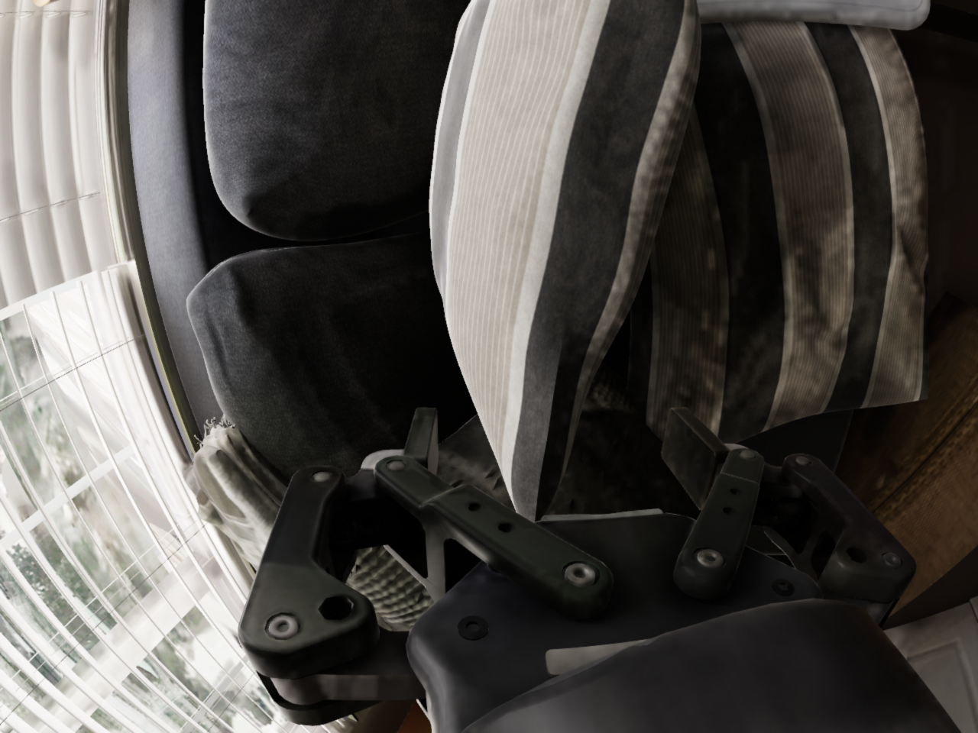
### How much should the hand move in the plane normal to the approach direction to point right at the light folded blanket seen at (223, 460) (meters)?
Aligning the claw with the light folded blanket seen at (223, 460) in the gripper's frame takes 0.285 m left and 0.141 m down.

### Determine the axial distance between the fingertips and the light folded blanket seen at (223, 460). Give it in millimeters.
198 mm along the approach axis.

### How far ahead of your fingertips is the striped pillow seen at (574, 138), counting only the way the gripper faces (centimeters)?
Estimated 6.6 cm.

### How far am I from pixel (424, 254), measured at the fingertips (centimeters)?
Something like 44.1 cm.

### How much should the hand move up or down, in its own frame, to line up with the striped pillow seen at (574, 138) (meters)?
The up/down offset of the striped pillow seen at (574, 138) from the tool axis, in the gripper's own frame, is 0.116 m up.

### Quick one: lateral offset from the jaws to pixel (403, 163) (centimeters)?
My estimate is 10.6 cm left.

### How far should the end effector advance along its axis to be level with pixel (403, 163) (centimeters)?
It's 35.4 cm.

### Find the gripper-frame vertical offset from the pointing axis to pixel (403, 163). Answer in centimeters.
In the end effector's frame, the vertical correction needed to align with pixel (403, 163) is 14.3 cm up.

